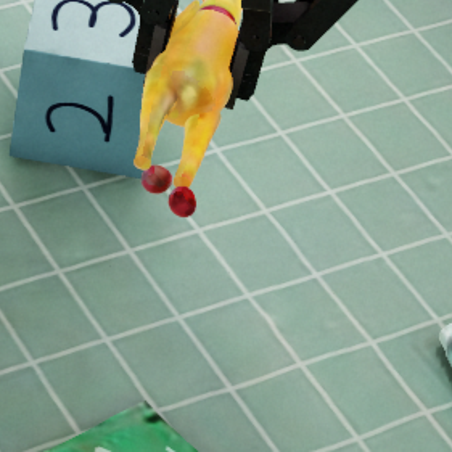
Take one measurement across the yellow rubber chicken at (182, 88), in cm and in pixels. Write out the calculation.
Physical size ≈ 3.7 cm
Opposite edges: (144, 77), (226, 102)
Size in the image = √((226 − 144)² + (102 − 77)²) = 86 px
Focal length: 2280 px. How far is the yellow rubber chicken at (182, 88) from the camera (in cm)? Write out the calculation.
Distance from the camera = focal length × physical size ÷ size in the image = 2280 × 3.7 ÷ 86 = 98.1 cm
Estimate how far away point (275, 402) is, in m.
1.037
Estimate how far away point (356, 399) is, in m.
1.044
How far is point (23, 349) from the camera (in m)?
1.042
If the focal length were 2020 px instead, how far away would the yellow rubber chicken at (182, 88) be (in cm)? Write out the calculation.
Distance from the camera = focal length × physical size ÷ size in the image = 2020 × 3.7 ÷ 86 = 86.9 cm
